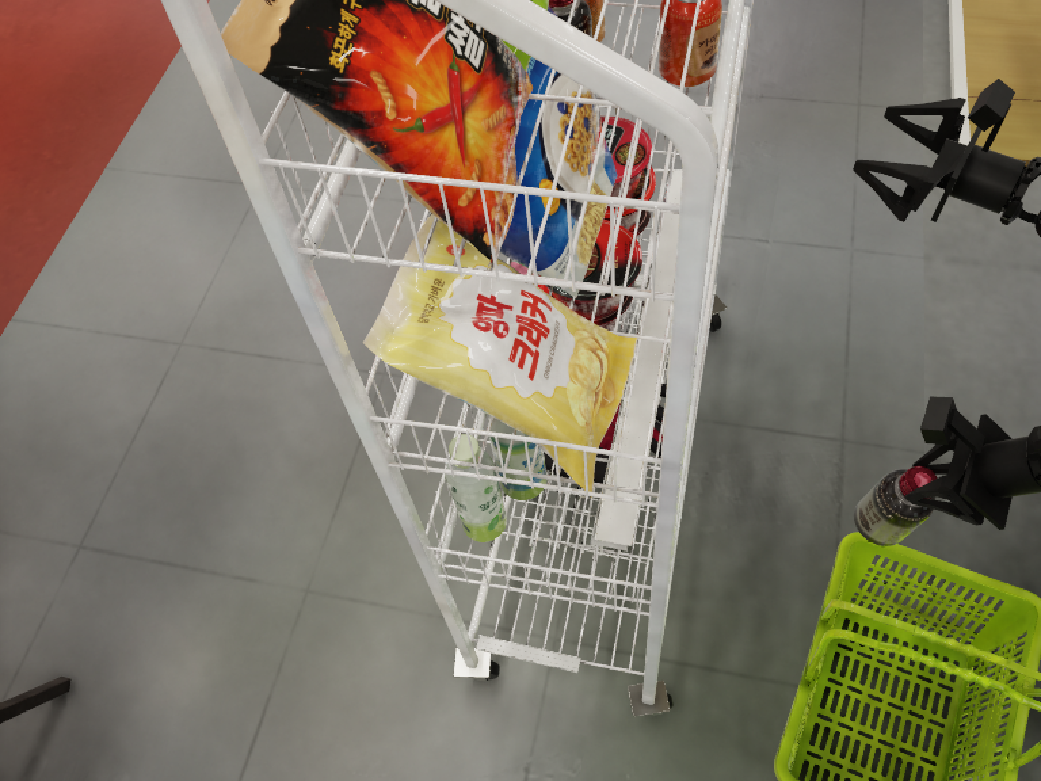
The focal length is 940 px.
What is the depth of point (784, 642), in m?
1.359
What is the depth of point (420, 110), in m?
0.535
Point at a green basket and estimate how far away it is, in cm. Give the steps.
Location: (1001, 627)
Endpoints: (907, 548), (907, 762)
Span in pixels = 762 − 548 = 214 px
True span ≈ 29.4 cm
Distance = focal length × true span ÷ span in pixels = 940 × 29.4 ÷ 214 = 129.1 cm
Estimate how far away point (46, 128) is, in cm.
210.9
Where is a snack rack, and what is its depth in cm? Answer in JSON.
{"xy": [523, 21], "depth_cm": 40.1}
